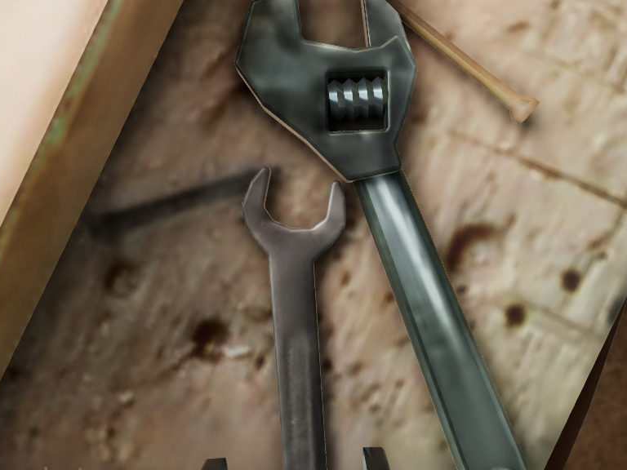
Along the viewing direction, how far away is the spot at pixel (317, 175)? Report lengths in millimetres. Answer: 176mm
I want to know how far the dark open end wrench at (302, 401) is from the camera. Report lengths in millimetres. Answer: 170mm
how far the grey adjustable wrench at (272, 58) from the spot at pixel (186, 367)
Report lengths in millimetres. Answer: 113mm
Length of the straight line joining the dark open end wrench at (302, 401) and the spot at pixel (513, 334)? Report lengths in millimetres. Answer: 79mm
